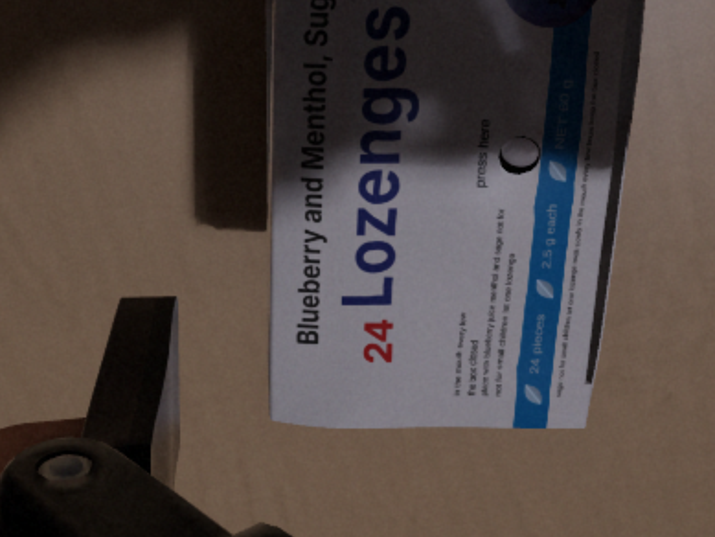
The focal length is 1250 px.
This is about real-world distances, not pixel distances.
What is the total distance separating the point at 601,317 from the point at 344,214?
0.056 m

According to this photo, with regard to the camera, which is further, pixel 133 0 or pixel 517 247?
pixel 133 0

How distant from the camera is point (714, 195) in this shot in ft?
1.104

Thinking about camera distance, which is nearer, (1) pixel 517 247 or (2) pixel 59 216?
(1) pixel 517 247

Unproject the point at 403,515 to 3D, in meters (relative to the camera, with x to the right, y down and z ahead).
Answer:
(0.013, 0.072, 0.373)

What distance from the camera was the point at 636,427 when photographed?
0.365 m

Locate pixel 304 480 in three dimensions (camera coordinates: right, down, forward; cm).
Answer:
(-1.6, 6.1, 36.6)

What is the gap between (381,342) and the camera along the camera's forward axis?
0.245 meters

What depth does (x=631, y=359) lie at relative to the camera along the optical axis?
35.6 centimetres

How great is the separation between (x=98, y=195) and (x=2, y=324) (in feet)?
0.154

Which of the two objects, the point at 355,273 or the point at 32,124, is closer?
the point at 355,273

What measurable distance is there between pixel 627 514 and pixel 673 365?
0.050 metres

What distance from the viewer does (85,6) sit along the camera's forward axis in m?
0.305

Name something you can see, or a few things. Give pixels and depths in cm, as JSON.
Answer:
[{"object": "small white box", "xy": [491, 197], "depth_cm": 23.3}]

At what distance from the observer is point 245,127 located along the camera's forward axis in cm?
32.0

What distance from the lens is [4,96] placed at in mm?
313

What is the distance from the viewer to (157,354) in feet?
0.453
